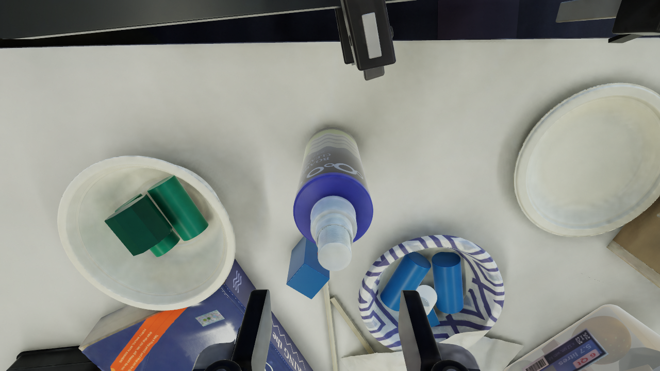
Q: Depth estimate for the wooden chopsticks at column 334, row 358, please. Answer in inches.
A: 17.9 in
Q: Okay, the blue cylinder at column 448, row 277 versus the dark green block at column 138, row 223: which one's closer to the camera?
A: the dark green block
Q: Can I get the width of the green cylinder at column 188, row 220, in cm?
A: 2.9 cm
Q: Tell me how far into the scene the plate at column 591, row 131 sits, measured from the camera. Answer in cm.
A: 35.5 cm
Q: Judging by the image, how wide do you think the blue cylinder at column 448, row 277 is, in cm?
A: 2.8 cm
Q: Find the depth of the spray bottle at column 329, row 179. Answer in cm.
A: 22.8 cm
